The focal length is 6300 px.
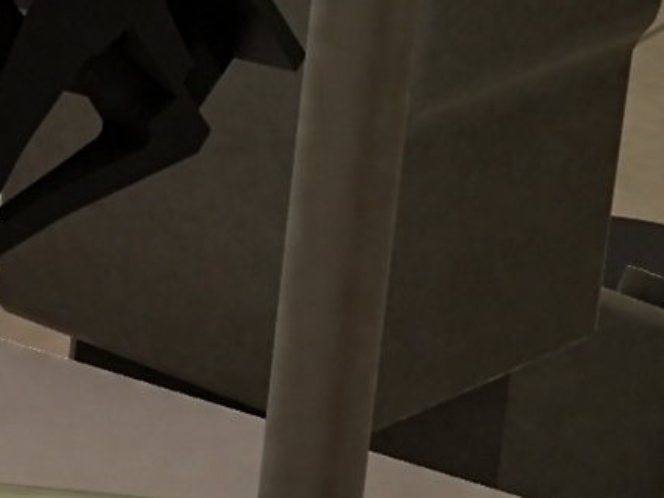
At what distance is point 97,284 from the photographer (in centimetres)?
221.2

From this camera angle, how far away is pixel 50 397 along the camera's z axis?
6.882 ft

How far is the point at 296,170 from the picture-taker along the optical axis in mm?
1276

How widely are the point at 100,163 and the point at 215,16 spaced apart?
0.165 ft

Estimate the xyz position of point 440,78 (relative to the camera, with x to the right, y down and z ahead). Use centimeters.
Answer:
(3.6, -5.7, 211.7)

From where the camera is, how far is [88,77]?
160.8 cm

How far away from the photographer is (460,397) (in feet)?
7.391

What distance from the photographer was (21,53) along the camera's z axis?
1.590 metres

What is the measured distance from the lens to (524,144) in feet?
7.199

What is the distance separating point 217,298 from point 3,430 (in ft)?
0.454

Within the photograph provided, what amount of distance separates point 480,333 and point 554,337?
0.167 ft

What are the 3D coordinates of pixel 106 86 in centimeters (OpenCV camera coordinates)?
(-5.7, -4.1, 160.7)

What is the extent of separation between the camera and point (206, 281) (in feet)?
7.158

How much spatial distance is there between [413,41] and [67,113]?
942 millimetres

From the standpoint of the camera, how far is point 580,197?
88.07 inches

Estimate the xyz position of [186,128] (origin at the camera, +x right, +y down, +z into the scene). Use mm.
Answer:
(-38, -31, 1621)

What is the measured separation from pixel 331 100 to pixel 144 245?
3.063 feet
